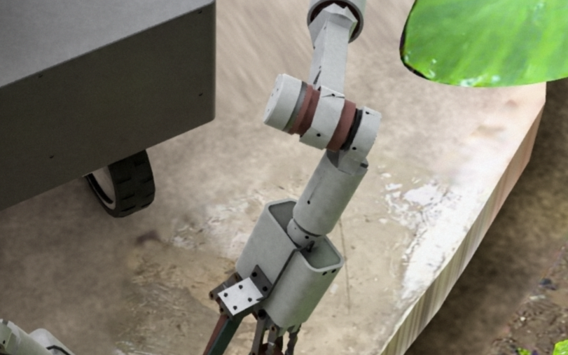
Depth estimate for the spot at pixel (351, 342), please. A rough figure will do. 6 feet.
closer to camera: the spot at pixel (277, 38) or the spot at pixel (80, 148)? The spot at pixel (80, 148).
Please compare the spot at pixel (441, 292) and the spot at pixel (320, 132) and say which is nearer to the camera. The spot at pixel (320, 132).
Estimate, in the real 3D scene, the distance from the spot at pixel (82, 35) to the spot at pixel (441, 292). A rough figure will do. 2 feet.
Compute the depth of the spot at pixel (82, 35) in camera coordinates. A rough figure will do. 5 feet.
In this photo, does the spot at pixel (388, 191) lie less than 20 feet from the point the shot was taken from? (yes/no) Yes.
